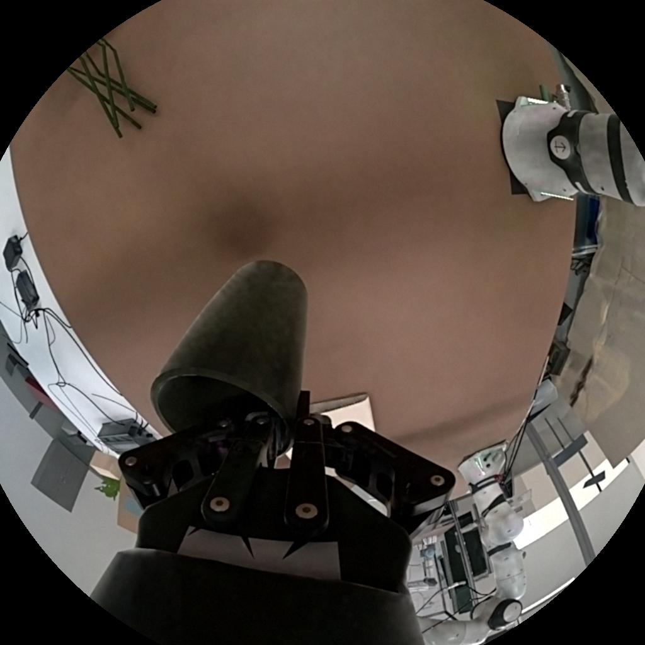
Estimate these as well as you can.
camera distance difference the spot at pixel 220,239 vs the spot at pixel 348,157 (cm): 5
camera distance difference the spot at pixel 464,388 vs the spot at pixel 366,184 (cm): 23
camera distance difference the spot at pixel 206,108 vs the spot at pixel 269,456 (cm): 11
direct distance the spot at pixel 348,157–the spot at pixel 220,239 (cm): 21
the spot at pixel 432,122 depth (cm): 24
